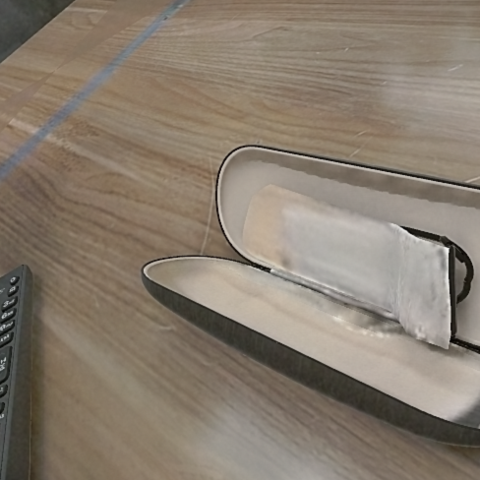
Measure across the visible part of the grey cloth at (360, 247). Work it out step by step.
Physical span ≈ 3.7 cm
Opposite edges: (341, 291), (374, 218)
Span in the image = √((374 - 341)² + (291 - 218)²) = 80 px
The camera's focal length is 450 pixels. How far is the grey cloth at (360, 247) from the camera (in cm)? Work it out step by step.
Distance = focal length × physical span / span in the image = 450 × 3.7 / 80 = 20.8 cm
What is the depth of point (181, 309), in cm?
17.2
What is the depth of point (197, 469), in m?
0.185
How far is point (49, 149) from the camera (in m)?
0.384
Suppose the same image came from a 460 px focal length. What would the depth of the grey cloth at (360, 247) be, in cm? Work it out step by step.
Distance = focal length × physical span / span in the image = 460 × 3.7 / 80 = 21.3 cm
